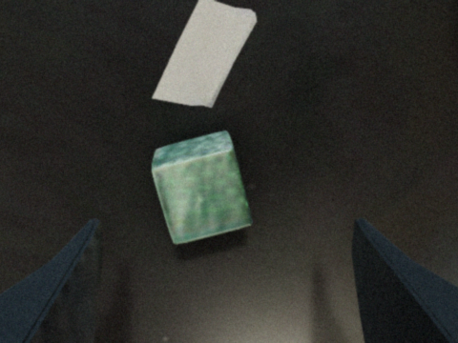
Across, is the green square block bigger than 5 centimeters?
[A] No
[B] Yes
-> [A]
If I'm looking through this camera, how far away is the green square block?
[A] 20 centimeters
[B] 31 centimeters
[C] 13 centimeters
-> [A]
